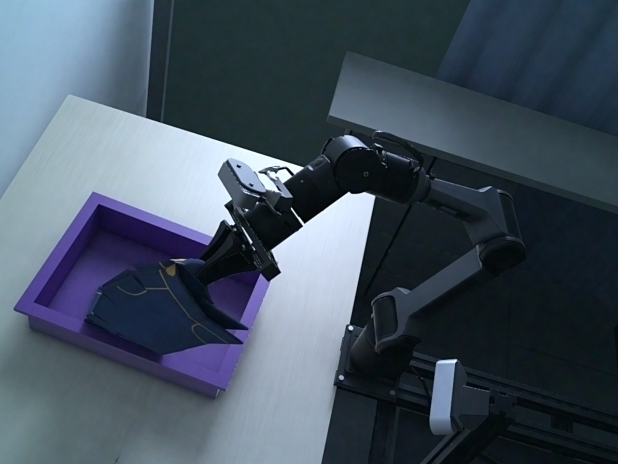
The z-distance from the camera to the spot at column 138, row 427 is 1.20 m.
Between the denim trousers @ column 150, row 313 and the spot at column 498, row 297, the one closer to the camera is the denim trousers @ column 150, row 313.
The camera sees the spot at column 293, row 451 at a depth of 1.23 m.
A straight line from the spot at column 498, row 297 to the denim trousers @ column 150, row 313 would be 1.72 m long.
The spot at column 360, row 415 is at a depth of 2.13 m.
The distance from the camera to the spot at column 2, row 80 is 1.26 m.
Straight-line distance, the spot at column 2, row 80 to the spot at column 138, row 427: 0.62 m.
The spot at column 343, row 64 sits 1.89 m from the camera.
